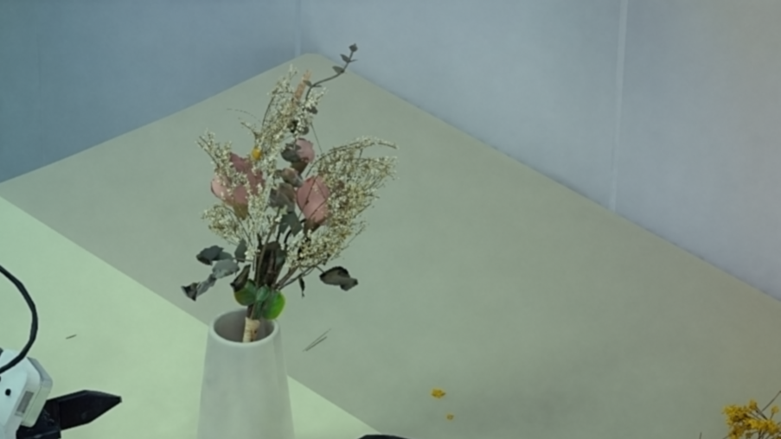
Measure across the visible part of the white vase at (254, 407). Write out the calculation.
True size: about 7.1 cm
Edges: (199, 402), (291, 411)
Size in the image = sqrt((291 - 199)^2 + (411 - 402)^2) = 92 px
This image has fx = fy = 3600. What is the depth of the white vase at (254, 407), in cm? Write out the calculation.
Depth = focal length * true size / size in the image = 3600 * 7.1 / 92 = 277.8 cm
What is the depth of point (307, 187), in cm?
274.3
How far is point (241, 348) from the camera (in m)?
2.733
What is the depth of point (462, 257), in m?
3.108
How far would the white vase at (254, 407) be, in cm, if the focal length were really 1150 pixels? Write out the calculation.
Depth = focal length * true size / size in the image = 1150 * 7.1 / 92 = 88.8 cm
